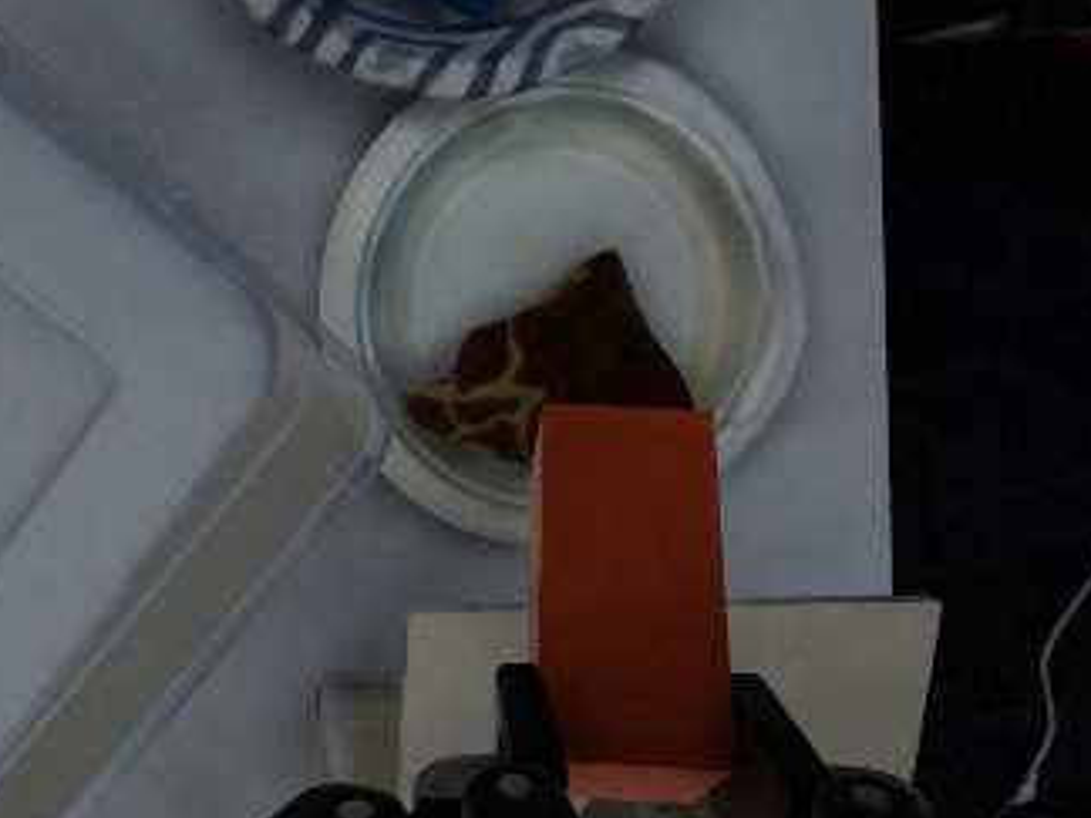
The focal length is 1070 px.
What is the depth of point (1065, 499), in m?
1.296
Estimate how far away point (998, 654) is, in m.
1.334
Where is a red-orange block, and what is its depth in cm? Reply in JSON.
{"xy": [658, 668], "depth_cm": 15.9}
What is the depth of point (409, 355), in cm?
33.4
